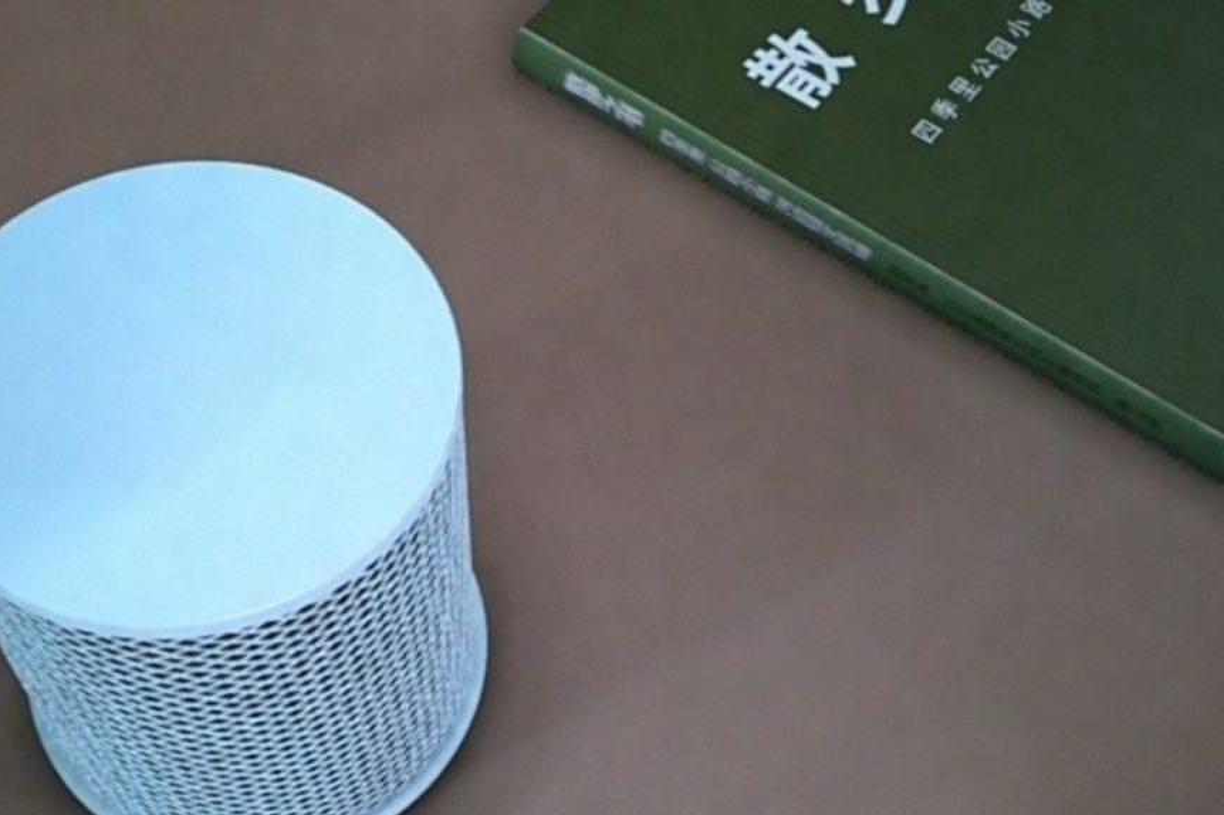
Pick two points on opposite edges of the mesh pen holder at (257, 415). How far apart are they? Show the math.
Physical size ~ 12.7 cm
Edges: (70, 189), (397, 814)
Size in the image = sqrt((397 - 70)**2 + (814 - 189)**2) = 705 px
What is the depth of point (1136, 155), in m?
0.380
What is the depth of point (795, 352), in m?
0.366
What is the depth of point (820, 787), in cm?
31.7
